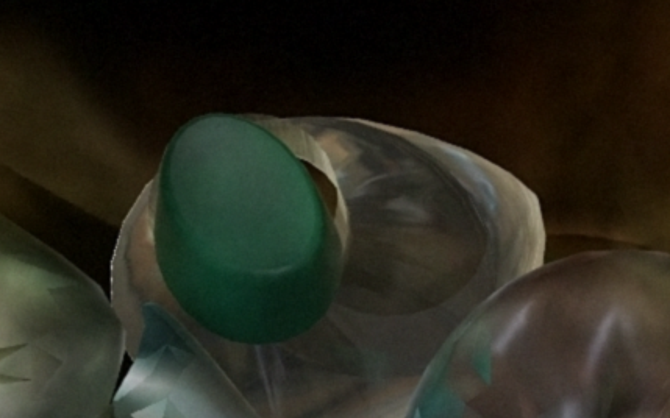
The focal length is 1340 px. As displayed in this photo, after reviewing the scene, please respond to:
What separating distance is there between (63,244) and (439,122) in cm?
8.9

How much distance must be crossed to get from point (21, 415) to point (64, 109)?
2.82 inches

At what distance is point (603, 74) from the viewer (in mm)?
228

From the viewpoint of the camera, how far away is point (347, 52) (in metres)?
0.220

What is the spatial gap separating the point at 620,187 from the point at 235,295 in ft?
0.362

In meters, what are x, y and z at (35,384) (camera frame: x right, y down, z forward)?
(-0.041, 0.024, 0.182)

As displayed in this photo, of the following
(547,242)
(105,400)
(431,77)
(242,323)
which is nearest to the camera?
(242,323)

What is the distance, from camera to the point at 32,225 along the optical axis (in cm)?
27.5

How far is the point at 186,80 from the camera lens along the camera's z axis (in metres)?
0.223

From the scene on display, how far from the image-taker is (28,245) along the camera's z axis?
0.198m

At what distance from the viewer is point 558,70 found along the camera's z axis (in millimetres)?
227

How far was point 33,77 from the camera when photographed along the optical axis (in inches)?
9.10

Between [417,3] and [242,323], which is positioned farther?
[417,3]

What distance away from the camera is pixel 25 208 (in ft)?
0.886

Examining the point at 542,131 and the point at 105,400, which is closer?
the point at 105,400

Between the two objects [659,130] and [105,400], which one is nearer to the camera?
[105,400]

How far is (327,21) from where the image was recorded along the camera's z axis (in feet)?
0.701

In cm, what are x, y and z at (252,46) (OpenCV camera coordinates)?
(-1.3, -2.6, 21.7)

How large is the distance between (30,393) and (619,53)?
11.0 centimetres

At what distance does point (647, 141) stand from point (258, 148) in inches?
3.65

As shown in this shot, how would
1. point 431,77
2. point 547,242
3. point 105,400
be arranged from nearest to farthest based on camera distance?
point 105,400 → point 431,77 → point 547,242

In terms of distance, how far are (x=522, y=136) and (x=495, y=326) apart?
0.165 ft

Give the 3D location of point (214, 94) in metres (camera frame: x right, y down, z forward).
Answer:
(-0.020, -0.019, 0.227)
